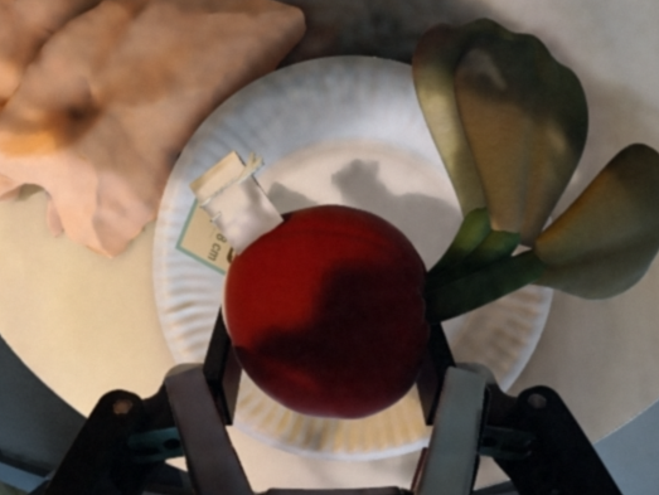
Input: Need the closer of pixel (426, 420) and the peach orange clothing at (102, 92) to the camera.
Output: pixel (426, 420)
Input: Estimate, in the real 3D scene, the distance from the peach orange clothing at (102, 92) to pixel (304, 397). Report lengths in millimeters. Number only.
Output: 192
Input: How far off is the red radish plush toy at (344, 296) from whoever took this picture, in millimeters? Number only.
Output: 109
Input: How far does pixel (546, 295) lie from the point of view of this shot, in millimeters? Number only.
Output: 206
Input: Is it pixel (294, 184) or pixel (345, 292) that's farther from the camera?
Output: pixel (294, 184)
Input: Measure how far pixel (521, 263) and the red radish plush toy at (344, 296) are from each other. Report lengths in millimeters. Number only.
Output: 57
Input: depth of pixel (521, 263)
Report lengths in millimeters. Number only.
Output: 121
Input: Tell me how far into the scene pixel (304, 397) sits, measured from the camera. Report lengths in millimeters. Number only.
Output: 116
